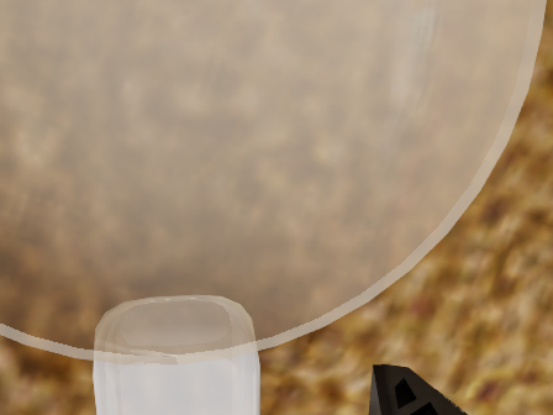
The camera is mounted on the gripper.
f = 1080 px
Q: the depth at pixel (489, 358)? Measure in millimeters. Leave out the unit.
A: 174
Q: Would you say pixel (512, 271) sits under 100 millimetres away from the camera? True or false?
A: false
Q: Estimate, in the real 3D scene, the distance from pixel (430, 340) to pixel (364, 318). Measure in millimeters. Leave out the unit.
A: 13
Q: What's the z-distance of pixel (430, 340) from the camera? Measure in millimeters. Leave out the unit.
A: 168
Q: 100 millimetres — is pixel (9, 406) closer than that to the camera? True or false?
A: false
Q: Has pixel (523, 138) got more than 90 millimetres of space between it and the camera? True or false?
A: true
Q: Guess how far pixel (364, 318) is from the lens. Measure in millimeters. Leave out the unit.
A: 161
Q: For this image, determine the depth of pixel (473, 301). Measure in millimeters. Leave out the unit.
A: 171
